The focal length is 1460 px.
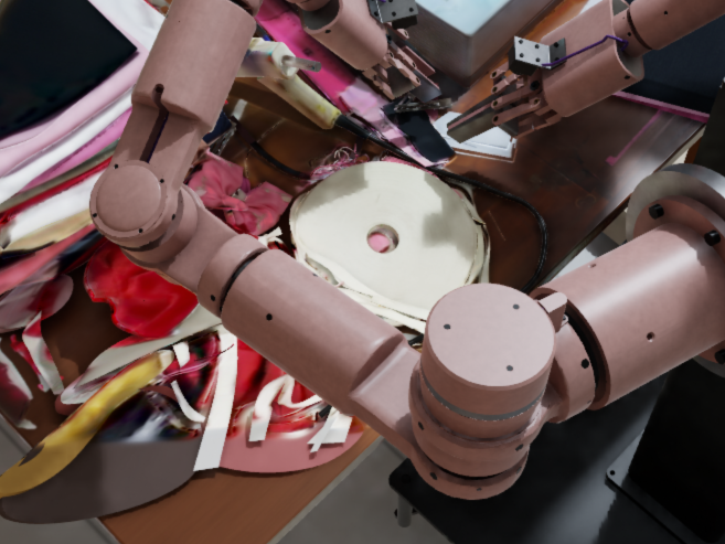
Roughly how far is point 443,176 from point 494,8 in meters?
0.172

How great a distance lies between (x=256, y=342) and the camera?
1078mm

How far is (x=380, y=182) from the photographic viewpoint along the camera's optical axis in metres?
1.418

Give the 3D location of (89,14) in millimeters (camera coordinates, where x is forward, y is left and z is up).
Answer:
(1347, 253, 239)

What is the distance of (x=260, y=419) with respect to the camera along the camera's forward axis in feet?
4.269

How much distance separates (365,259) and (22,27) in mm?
385

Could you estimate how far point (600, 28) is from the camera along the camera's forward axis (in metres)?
1.279

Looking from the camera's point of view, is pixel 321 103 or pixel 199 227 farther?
pixel 321 103

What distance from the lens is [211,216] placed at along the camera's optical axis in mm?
1129

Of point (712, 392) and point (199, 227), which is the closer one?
point (199, 227)

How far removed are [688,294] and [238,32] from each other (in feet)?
1.254

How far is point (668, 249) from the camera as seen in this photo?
102.3 cm

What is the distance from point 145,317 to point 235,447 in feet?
0.465

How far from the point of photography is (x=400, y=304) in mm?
1352

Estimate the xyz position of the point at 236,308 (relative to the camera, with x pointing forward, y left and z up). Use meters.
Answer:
(1.077, 0.093, -0.027)

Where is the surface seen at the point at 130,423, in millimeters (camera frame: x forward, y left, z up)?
(1300, 205, -134)

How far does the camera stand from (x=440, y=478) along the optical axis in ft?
3.316

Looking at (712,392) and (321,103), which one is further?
(712,392)

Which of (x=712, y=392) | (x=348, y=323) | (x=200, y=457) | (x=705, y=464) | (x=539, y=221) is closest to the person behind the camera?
(x=348, y=323)

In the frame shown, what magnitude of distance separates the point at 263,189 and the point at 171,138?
1.110ft

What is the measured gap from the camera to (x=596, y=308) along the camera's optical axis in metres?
0.988

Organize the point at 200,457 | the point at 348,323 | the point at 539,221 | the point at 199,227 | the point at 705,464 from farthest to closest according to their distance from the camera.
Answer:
1. the point at 705,464
2. the point at 539,221
3. the point at 200,457
4. the point at 199,227
5. the point at 348,323

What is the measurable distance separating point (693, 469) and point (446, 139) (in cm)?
53.2
